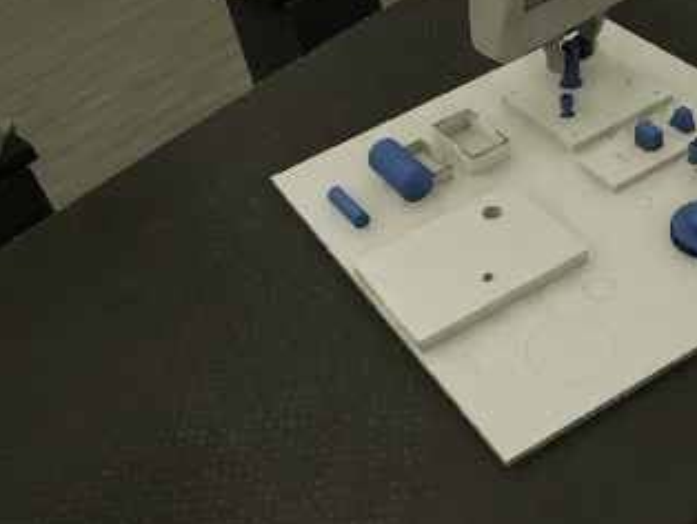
[request] From the camera's point of view, is the white task board located at <567, 296> or the large blue cylinder located at <413, 185> farther away?
[reply] The large blue cylinder is the farther one.
[request] The spot at pixel <340, 169> closer than 170 cm to the lens? (Y/N)
[reply] Y
[request] distance the spot at pixel <300, 101> and the white task board located at <567, 296>
Answer in centimeters.
[reply] Best guess: 39.8 cm.
[request] Tell me the distance between the large blue cylinder located at <413, 185> and the spot at pixel <85, 325>. Answer in centimeters.
[reply] ~29.6 cm
[request] I need to know which of the spot at pixel <187, 365> and the spot at pixel <520, 105> is farther from the camera.
[reply] It would be the spot at pixel <520, 105>.
[request] Say the depth of the spot at pixel <582, 349>. Answer in centimeters.
[reply] 64.2 cm.
